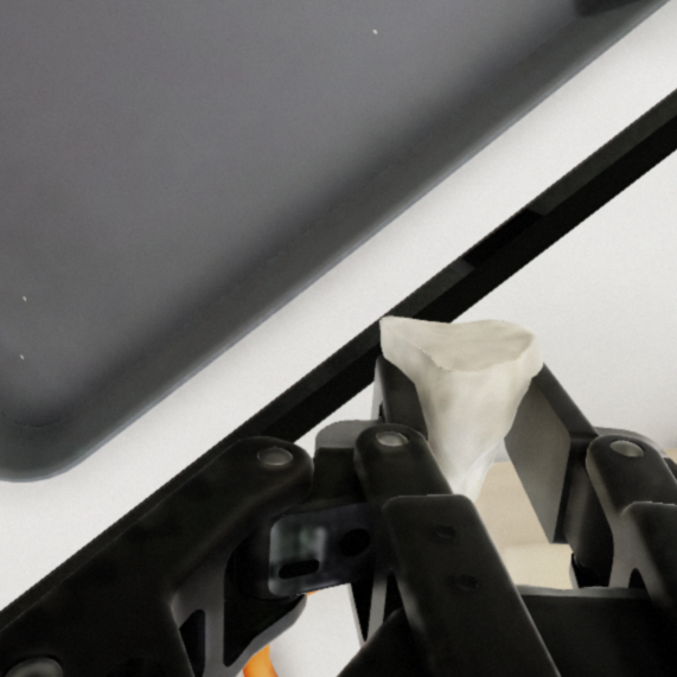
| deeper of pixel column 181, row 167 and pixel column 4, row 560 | pixel column 4, row 560 |
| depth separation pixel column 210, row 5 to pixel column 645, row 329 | 7.7 centimetres |
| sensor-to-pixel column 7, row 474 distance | 25.8 centimetres |
